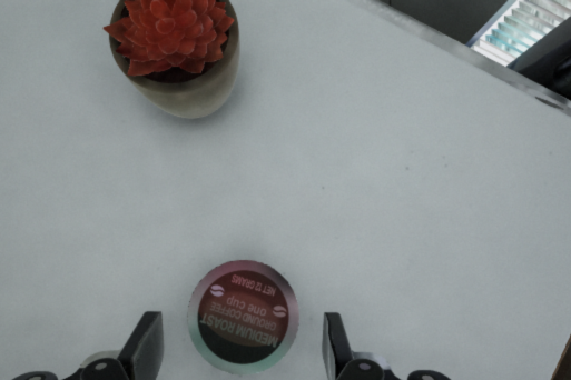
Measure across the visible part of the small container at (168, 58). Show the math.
Actual size ≈ 5.8 cm
Edges: (113, 58), (239, 58)
Size in pixels = 239 − 113 = 126 px
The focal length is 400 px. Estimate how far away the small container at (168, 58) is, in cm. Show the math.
Depth = focal length × actual size / size in pixels = 400 × 5.8 / 126 = 18.4 cm
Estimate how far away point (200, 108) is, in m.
0.207
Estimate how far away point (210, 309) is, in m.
0.174
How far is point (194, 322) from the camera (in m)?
0.173
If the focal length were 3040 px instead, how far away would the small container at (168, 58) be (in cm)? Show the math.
Depth = focal length × actual size / size in pixels = 3040 × 5.8 / 126 = 139.9 cm
